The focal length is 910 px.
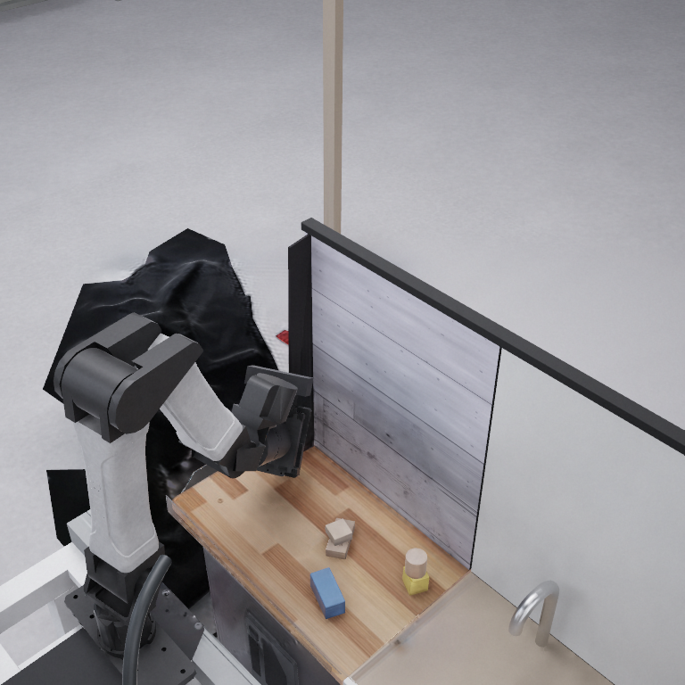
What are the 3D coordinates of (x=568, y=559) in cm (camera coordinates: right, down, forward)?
(26.7, 25.7, 107.7)

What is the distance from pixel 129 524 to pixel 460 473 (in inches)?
16.51

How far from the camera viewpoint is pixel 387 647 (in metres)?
1.156

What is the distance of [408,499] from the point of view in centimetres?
129.1

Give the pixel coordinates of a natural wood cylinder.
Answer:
(416, 566)

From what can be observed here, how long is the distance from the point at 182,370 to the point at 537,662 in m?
0.586

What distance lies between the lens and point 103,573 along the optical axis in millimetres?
1046

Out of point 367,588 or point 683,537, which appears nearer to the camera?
point 683,537

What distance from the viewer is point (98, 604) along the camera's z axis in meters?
1.074

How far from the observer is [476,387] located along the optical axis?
106.6cm

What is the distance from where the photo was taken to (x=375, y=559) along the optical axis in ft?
4.142

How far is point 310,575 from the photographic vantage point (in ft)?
3.970

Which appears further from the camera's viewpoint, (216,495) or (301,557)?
(216,495)

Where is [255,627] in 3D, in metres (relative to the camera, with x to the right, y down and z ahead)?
(-0.126, 0.413, 1.320)

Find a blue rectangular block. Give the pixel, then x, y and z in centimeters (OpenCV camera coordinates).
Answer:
(333, 606), at (-1.2, 34.1, 117.5)

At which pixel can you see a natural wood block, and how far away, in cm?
(344, 534), 126.1 cm

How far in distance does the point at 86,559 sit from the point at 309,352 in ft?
1.411

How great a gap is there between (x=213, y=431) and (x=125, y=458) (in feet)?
0.472

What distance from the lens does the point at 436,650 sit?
115.2 centimetres

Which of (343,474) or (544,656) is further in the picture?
(343,474)
